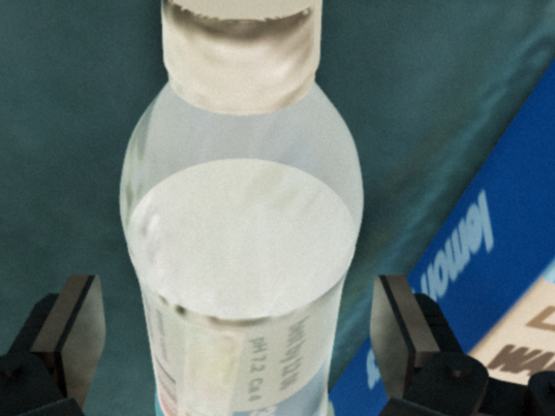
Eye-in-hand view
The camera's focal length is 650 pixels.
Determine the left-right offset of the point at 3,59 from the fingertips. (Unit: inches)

left by 2.3

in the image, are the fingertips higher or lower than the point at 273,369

higher

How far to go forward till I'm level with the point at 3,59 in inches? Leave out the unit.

0.7

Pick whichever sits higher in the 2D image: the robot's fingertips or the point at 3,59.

the point at 3,59

